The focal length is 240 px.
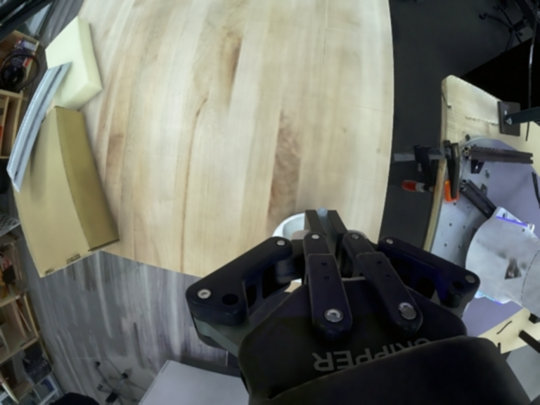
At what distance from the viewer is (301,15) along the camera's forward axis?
1.127 feet

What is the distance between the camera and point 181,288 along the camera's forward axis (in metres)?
1.359

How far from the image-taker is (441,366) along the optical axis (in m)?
0.026

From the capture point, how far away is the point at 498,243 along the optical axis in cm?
26.3

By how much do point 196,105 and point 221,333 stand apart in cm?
38.6

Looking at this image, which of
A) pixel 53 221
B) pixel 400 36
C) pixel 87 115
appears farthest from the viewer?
pixel 400 36

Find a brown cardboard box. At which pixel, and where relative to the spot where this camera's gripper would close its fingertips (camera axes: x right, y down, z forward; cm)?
[46, 204], offset (-48.0, -0.9, 16.1)

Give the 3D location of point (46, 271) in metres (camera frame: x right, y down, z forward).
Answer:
(-0.496, 0.154, 0.347)

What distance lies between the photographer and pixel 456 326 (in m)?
0.058

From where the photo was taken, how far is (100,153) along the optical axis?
1.305 feet

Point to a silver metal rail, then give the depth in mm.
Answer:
[37,110], 291 mm

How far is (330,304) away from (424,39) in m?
1.809

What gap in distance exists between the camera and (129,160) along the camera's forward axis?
1.293ft

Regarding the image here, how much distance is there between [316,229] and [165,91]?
394mm

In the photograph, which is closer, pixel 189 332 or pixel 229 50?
pixel 229 50

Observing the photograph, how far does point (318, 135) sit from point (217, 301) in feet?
1.106

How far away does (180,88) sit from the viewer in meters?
0.374

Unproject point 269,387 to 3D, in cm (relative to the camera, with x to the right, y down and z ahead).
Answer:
(0.0, 4.7, 4.8)

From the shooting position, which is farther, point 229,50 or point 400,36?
point 400,36
